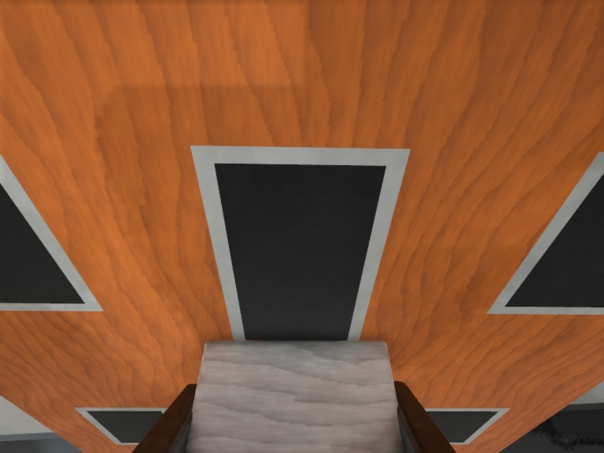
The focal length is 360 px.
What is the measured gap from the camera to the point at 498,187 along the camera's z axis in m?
0.06

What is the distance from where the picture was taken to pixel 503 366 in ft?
0.34

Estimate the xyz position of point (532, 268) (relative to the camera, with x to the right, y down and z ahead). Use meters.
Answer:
(0.046, 0.008, 0.073)

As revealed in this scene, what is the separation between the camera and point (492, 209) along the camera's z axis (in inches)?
2.42

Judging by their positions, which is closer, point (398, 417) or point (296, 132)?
point (296, 132)

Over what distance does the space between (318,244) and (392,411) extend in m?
0.04

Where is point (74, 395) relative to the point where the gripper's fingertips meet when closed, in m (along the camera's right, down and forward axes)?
(-0.072, 0.010, 0.022)

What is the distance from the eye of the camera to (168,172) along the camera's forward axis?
5.6cm

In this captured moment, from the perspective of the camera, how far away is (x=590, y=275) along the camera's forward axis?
2.94 inches

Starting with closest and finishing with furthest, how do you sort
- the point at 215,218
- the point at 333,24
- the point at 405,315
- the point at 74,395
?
1. the point at 333,24
2. the point at 215,218
3. the point at 405,315
4. the point at 74,395

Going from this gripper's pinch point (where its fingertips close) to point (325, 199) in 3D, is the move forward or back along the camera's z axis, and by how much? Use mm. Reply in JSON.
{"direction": "back", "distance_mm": 35}

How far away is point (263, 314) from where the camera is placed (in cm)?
8.4

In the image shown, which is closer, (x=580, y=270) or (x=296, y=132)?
(x=296, y=132)

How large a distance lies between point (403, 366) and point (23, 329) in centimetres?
9.9

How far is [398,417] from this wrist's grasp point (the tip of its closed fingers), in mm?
28

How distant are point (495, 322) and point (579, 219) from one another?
0.03 meters

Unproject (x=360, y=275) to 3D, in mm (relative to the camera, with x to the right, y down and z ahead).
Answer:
(12, 10, 74)

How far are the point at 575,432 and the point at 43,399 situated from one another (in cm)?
31.5

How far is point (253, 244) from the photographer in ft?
0.22

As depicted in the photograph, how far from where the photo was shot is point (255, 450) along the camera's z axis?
0.07 metres

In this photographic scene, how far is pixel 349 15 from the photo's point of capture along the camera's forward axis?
4.1 cm

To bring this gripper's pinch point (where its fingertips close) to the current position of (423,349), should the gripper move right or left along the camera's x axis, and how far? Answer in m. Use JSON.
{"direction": "right", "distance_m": 0.034}

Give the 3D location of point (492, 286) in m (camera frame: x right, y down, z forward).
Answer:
(0.040, 0.013, 0.077)

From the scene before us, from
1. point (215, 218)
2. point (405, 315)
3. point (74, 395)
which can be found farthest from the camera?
point (74, 395)

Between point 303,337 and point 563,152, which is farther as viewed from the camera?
point 303,337

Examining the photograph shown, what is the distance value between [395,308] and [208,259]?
0.04 meters
